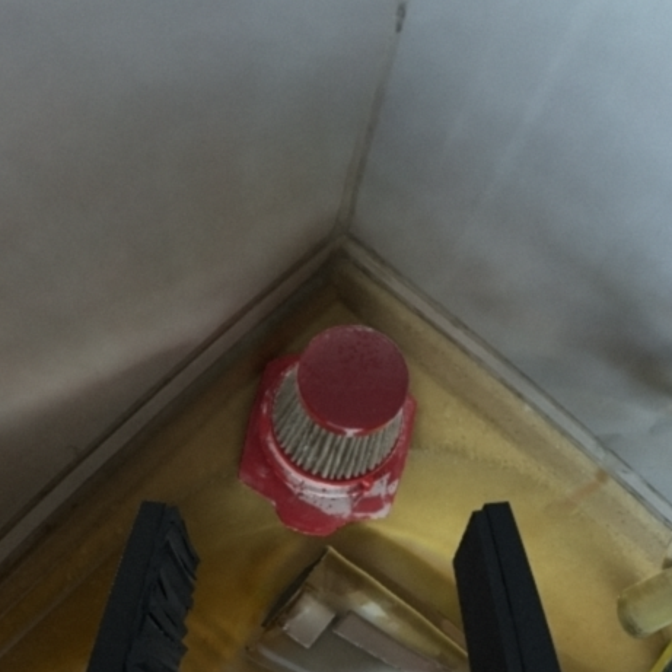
1. Is point [136, 535] more than 16 cm from where the picture was taken? True or false?
false
2. Say the depth of the red pleated filter located at [359, 417]. (in cm)
18.1
3. Is point [204, 570] more remote from the camera than point [646, 155]? True or false?
true
4. How far away does point [617, 411] sit from the point where this was shot? (in cm)
22.7
5. Does the gap between the lens and point [601, 538] exceed 14 cm? True or false?
true
6. What's the straight distance from the red pleated filter located at [359, 417] over to point [646, 155]? (in cm)
15.0
